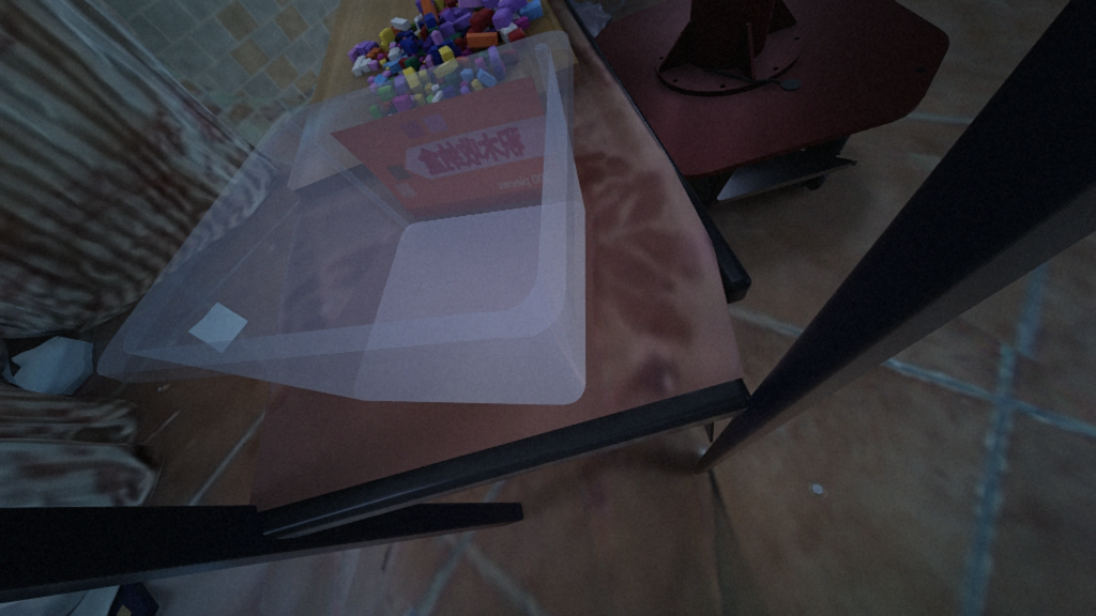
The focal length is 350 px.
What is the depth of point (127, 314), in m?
1.230
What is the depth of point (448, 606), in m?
0.565
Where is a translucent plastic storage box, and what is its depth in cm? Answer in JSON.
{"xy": [477, 249], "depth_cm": 27.0}
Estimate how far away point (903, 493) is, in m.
0.486
